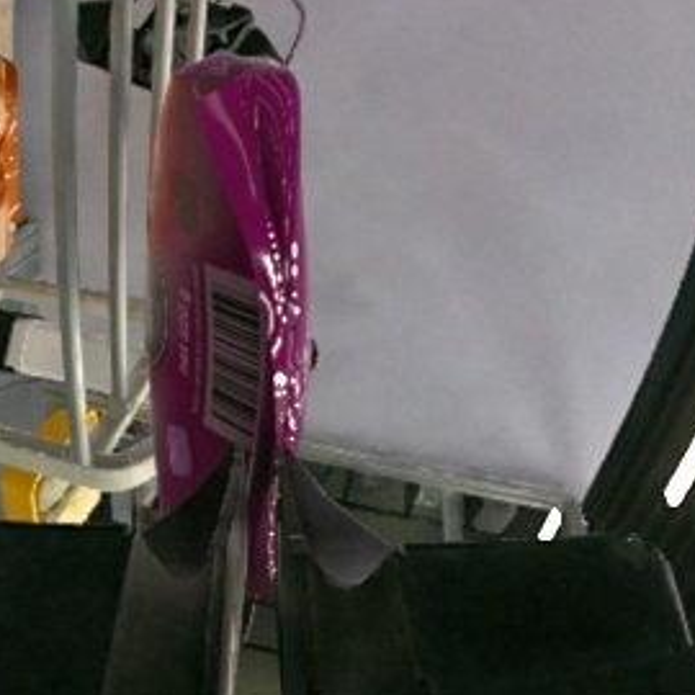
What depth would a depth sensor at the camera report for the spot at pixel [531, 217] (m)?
0.789 metres.
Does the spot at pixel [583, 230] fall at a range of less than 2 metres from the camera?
Yes.
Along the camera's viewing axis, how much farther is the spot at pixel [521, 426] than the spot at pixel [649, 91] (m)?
0.237 metres.
